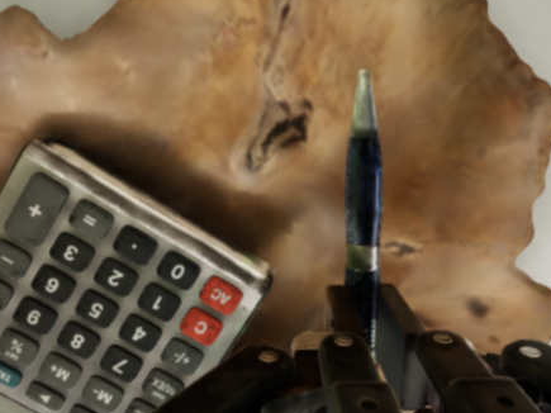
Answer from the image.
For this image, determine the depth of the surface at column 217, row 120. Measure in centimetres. 17.7 centimetres, roughly.
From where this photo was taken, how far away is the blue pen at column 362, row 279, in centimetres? The camera is 15.3 centimetres from the blue pen at column 362, row 279.
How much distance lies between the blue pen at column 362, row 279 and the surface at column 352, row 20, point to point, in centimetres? ~8.4 centimetres
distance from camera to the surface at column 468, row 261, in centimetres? Maybe 18.3 centimetres.
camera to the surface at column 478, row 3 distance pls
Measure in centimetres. It's about 16.0 centimetres away.
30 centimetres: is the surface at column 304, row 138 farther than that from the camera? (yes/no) no
